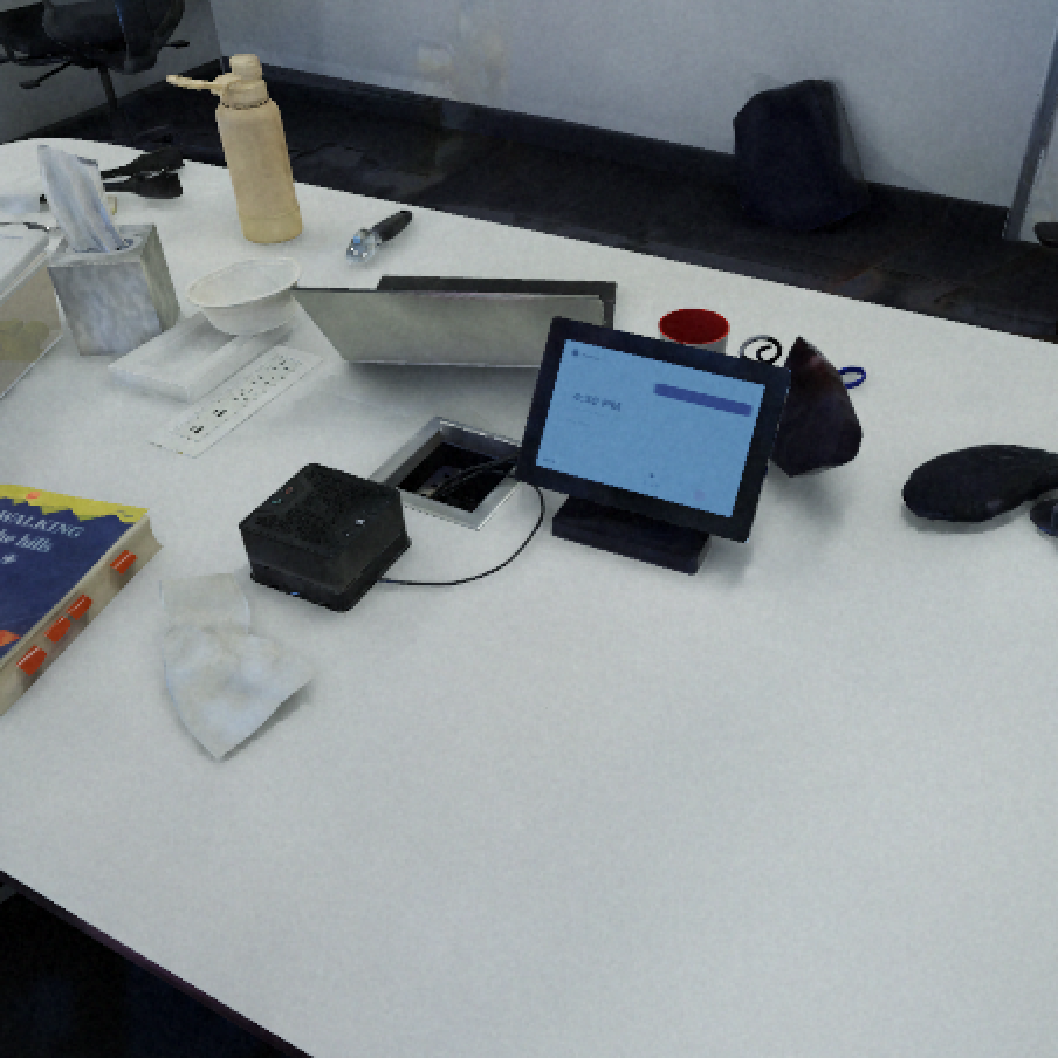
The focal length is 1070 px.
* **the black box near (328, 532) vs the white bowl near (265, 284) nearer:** black box
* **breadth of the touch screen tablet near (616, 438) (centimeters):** 26.1
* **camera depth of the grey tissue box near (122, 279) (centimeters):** 134.2
